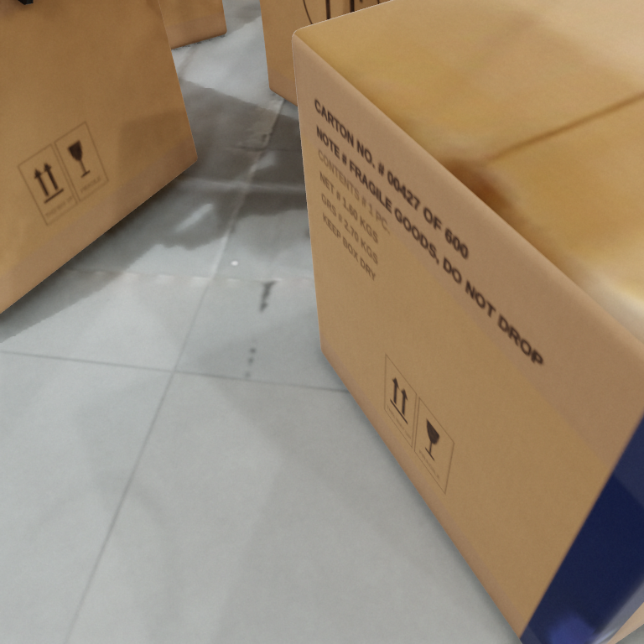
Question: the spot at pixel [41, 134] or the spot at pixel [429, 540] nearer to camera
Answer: The spot at pixel [429, 540]

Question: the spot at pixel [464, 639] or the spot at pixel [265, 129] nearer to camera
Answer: The spot at pixel [464, 639]

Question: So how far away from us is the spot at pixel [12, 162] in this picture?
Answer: Approx. 610 mm

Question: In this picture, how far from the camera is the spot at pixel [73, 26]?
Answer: Approx. 603 mm

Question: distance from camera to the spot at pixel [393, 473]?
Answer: Approx. 558 mm

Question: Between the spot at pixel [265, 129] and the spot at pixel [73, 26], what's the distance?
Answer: Approx. 329 mm

